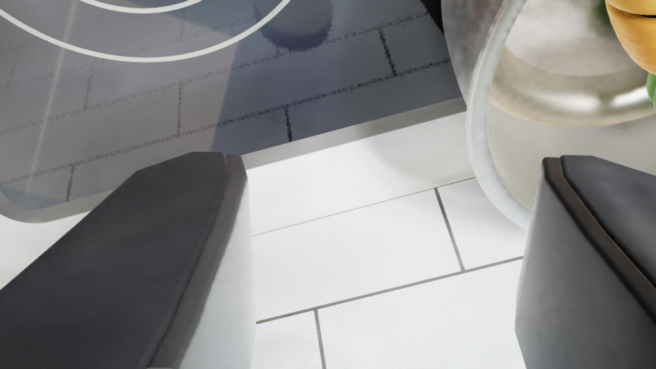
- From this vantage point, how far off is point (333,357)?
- 19.8 cm
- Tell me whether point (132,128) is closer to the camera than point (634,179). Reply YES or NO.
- NO
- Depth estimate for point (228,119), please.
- 18.9 cm
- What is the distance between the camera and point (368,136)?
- 20.3 cm
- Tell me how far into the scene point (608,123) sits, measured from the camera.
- 19.8 cm
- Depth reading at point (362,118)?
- 19.7 cm
